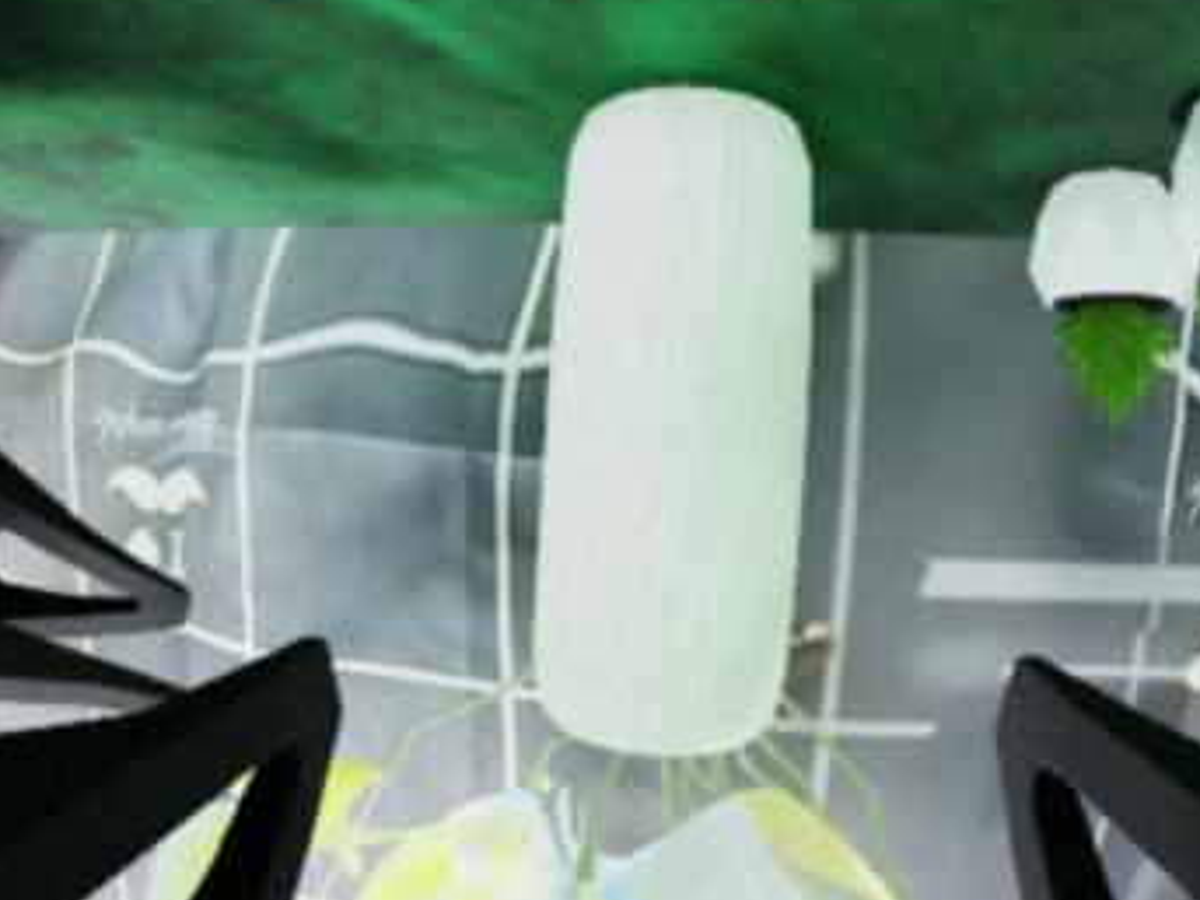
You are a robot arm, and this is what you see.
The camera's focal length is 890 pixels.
**Question:** Can you estimate how long the white ribbed vase is?
A. 88 millimeters
B. 177 millimeters
C. 355 millimeters
D. 713 millimeters
**Answer:** B

**Question:** What's the grasp width for the white ribbed vase?
A. 154 millimeters
B. 71 millimeters
**Answer:** B

**Question:** From where this photo was taken, how far away is the white ribbed vase?
A. 410 millimeters
B. 218 millimeters
**Answer:** B

**Question:** how far the yellow lily at [474, 884] from the white ribbed vase at [711, 597]
A. 144 millimeters
B. 216 millimeters
**Answer:** A

